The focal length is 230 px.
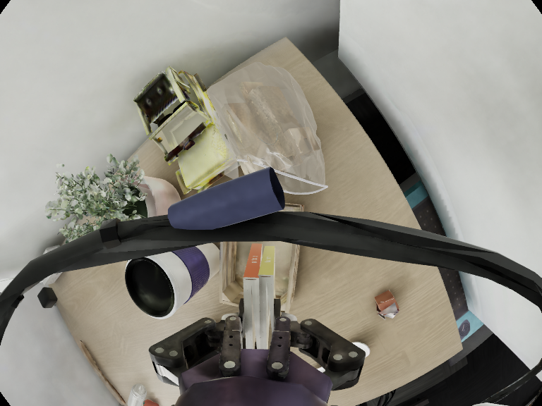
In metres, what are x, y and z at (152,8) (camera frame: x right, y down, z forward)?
(-0.157, -0.259, 0.195)

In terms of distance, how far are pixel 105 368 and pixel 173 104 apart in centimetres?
89.4

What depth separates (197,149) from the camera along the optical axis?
12.89 inches

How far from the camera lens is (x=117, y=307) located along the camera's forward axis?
459mm

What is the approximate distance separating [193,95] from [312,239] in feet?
1.245

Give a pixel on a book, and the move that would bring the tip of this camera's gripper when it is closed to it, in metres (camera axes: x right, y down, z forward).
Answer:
[265,287], offset (0.005, -0.034, -0.031)

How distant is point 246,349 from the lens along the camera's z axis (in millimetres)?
123

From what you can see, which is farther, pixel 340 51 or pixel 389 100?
pixel 340 51

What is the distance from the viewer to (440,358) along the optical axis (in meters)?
0.301

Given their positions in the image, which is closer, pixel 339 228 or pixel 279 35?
pixel 339 228

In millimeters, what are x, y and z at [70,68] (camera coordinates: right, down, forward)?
(-277, -186, 186)

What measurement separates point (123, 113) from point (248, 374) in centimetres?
44.7

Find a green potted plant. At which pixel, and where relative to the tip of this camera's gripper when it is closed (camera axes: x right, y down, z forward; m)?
(140, 203), offset (-0.197, -0.099, 0.119)

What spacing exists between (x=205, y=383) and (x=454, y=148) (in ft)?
1.218

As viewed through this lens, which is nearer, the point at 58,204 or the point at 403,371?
the point at 58,204

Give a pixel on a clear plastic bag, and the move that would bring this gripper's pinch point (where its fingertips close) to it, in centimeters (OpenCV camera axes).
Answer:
(277, 121), offset (1.8, -20.0, 6.8)

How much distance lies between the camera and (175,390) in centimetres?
43.6

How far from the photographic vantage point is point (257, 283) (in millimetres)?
166

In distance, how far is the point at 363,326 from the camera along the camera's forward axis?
33.7 centimetres

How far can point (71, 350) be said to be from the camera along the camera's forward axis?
1.693 ft
